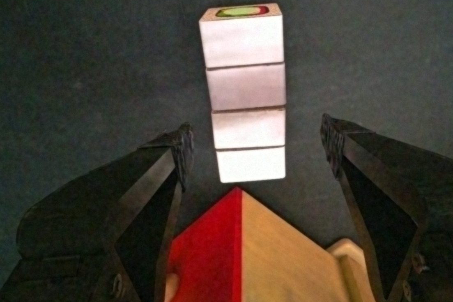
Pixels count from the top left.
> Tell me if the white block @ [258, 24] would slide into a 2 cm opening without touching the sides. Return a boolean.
False
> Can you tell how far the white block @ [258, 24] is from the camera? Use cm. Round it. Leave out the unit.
14
